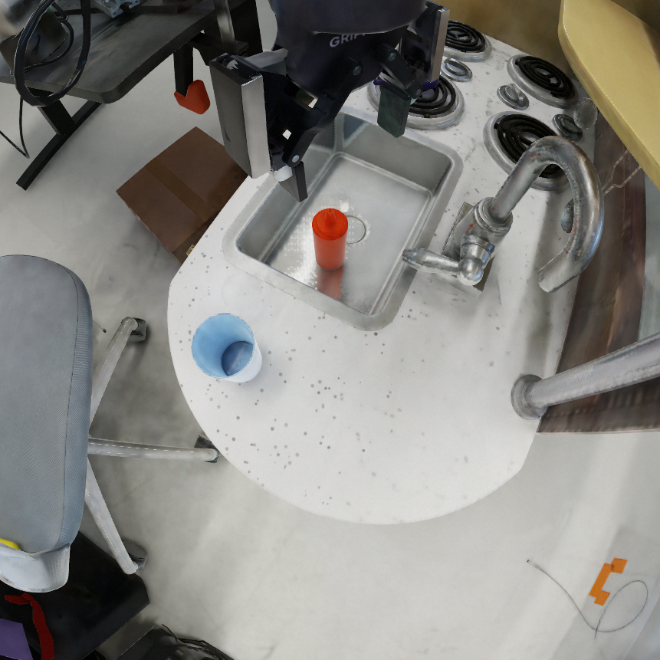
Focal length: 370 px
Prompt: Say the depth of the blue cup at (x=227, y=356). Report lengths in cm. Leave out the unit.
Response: 32.5

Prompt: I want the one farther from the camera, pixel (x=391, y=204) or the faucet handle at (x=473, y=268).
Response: pixel (x=391, y=204)

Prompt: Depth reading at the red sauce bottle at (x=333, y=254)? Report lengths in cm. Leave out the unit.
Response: 37.8

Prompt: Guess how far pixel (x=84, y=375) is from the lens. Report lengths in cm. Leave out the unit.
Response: 43.6

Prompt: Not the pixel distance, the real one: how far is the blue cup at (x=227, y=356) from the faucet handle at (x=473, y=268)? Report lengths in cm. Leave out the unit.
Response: 22.7

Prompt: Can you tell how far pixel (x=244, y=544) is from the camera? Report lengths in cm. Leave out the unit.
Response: 77.4

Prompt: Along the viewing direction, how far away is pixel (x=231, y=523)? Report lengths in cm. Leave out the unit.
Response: 78.7

